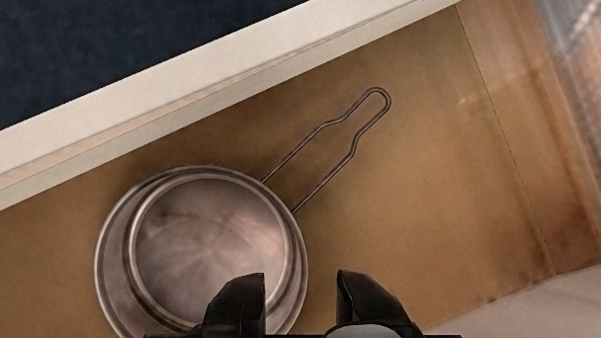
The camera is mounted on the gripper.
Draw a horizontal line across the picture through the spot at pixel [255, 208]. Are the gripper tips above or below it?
below
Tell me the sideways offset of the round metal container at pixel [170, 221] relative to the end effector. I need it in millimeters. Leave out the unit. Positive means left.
+64
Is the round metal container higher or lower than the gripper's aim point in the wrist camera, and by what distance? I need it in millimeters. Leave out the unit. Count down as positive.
-17
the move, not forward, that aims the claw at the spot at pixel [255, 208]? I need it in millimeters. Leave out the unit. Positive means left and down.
(+21, -24)
